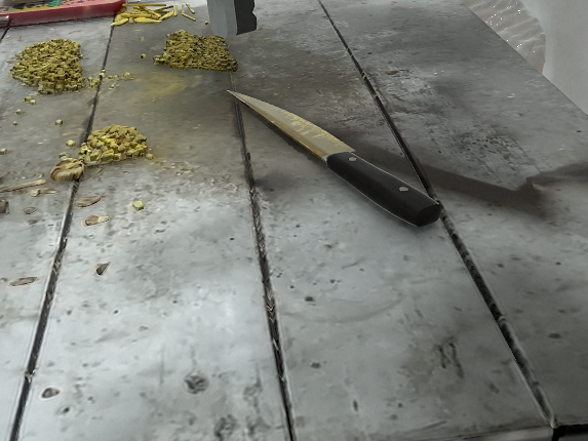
the smartphone at pixel (64, 1) depth: 63 centimeters
farther target (the kitchen knife at pixel (325, 146), pixel (69, 50)): pixel (69, 50)
measured depth of pixel (119, 350): 27 centimeters
est. distance pixel (153, 342) to the smartphone at pixel (64, 1): 45 centimeters
farther of pixel (116, 18) and pixel (339, 117): pixel (116, 18)
further back: pixel (153, 342) or pixel (67, 66): pixel (67, 66)
depth of pixel (2, 75): 52 centimeters
